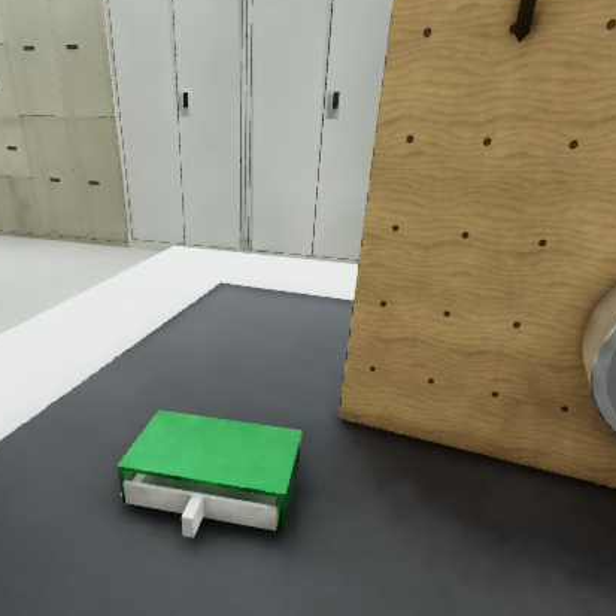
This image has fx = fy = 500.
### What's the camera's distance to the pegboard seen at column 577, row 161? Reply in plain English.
Roughly 365 millimeters from the viewpoint.

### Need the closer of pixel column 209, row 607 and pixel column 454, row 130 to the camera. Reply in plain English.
Pixel column 209, row 607 is nearer the lens.

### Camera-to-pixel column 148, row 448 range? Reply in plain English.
About 351 millimeters.

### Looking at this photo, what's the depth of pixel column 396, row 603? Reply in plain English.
Somewhere near 284 millimeters.

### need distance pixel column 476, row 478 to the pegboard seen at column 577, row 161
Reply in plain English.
Approximately 235 millimeters.

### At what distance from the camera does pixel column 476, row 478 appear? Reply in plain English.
It's roughly 411 millimeters from the lens.

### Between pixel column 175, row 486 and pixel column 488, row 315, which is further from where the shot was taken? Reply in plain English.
Pixel column 488, row 315, I'd say.

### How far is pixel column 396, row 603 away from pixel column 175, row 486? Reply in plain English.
approx 176 millimeters

